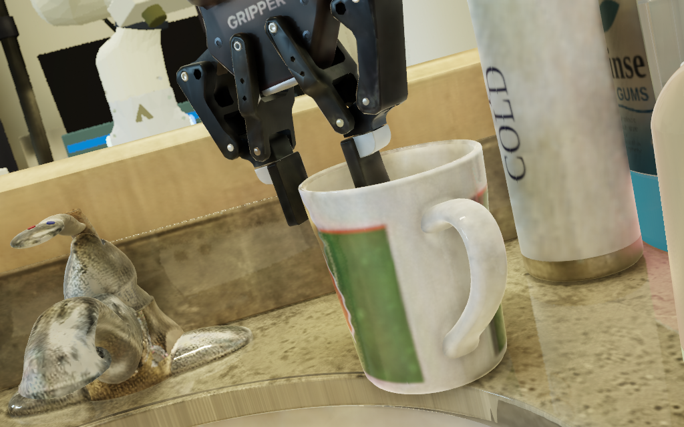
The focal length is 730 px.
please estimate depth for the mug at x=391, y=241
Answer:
The image puts the mug at x=391, y=241 at a depth of 32.7cm.
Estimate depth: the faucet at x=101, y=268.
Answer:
In camera coordinates, the faucet at x=101, y=268 has a depth of 43.9cm.
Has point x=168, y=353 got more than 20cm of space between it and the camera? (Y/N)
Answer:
Y
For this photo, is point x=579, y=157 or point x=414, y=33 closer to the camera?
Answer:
Checking point x=579, y=157 against point x=414, y=33, the one with less depth is point x=579, y=157.
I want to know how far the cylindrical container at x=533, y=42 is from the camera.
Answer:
Measured from the camera, the cylindrical container at x=533, y=42 is 40.6cm away.
